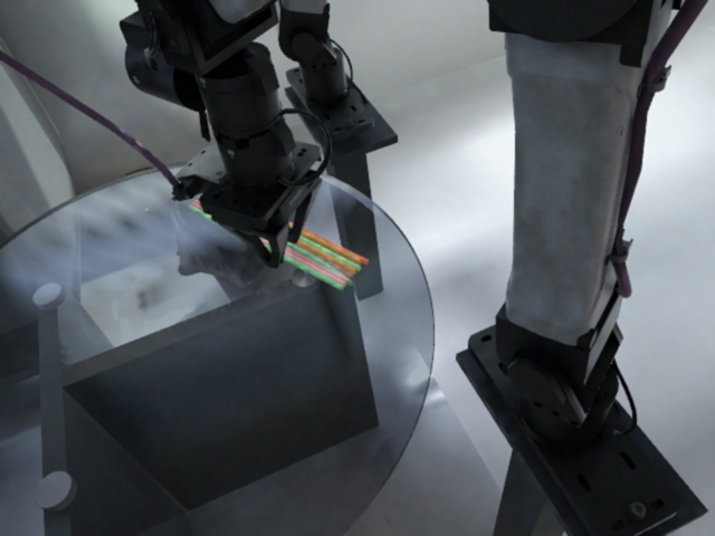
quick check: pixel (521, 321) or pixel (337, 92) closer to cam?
Pixel (521, 321)

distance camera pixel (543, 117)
~256 millimeters

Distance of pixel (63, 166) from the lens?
~1143 millimeters

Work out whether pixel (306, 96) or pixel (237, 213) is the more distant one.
Pixel (306, 96)

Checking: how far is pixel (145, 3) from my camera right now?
~343 millimeters

